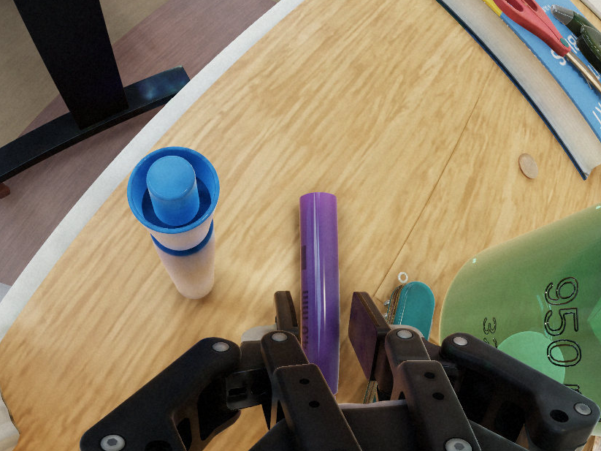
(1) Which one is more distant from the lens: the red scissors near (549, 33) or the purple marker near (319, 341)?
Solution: the red scissors
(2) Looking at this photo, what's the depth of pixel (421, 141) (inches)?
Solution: approximately 9.1 in
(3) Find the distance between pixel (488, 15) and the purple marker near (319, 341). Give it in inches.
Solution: approximately 10.5 in
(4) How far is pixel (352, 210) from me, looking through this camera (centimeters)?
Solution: approximately 20.7 cm
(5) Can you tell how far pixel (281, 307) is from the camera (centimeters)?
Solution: approximately 14.7 cm
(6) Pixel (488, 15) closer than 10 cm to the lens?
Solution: no
